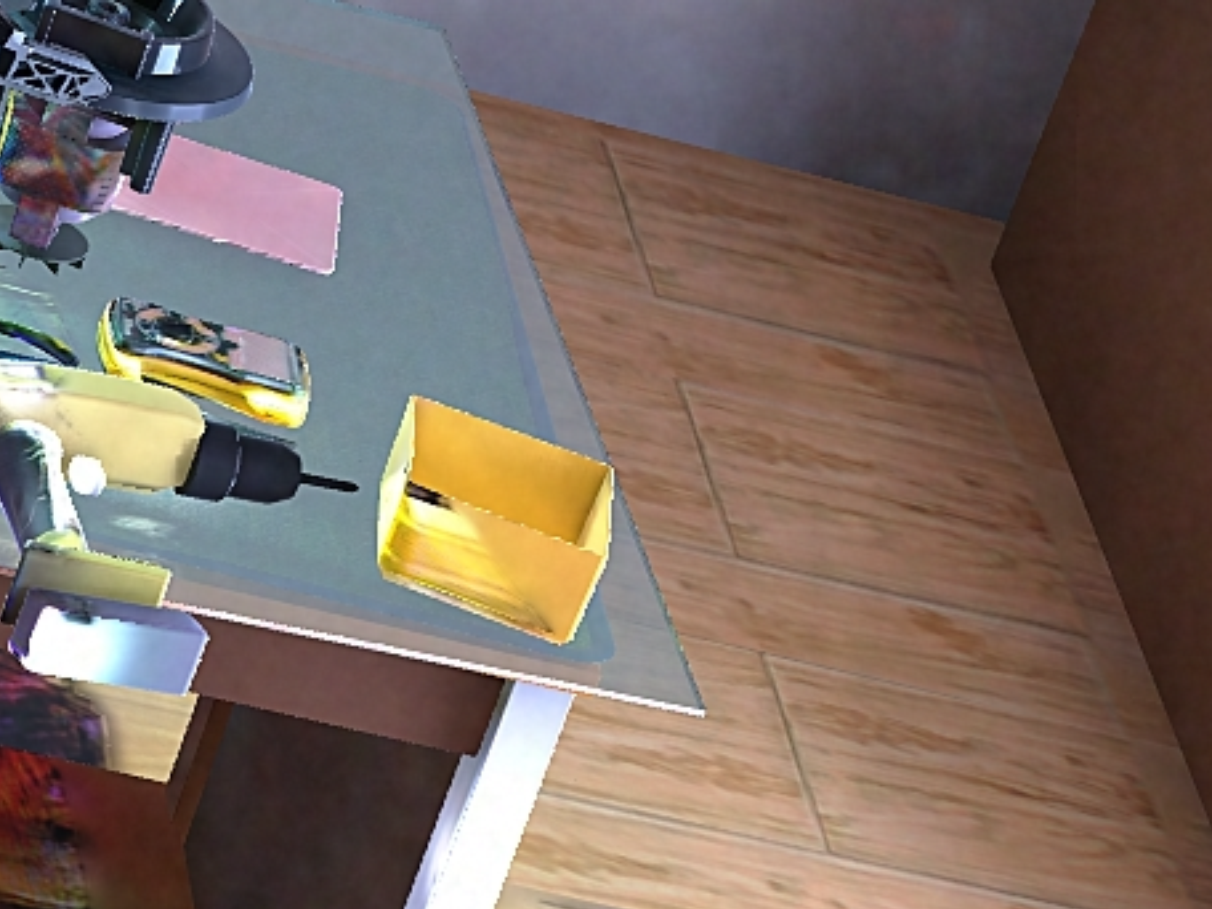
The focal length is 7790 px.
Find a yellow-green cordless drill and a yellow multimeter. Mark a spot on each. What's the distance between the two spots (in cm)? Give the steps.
Yellow-green cordless drill: pixel (104, 612), depth ≈ 411.4 cm
Yellow multimeter: pixel (283, 392), depth ≈ 441.4 cm
Gap across the image ≈ 16.2 cm
Depth gap = 441.4 - 411.4 = 30.0 cm
Distance = √(gap across the image² + depth gap²) = √(16.2² + 30.0²) = 34.1 cm
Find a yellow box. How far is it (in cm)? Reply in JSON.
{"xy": [524, 564], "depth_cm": 426.4}
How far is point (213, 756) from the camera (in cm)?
505.5
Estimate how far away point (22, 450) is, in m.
4.208
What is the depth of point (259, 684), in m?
4.318
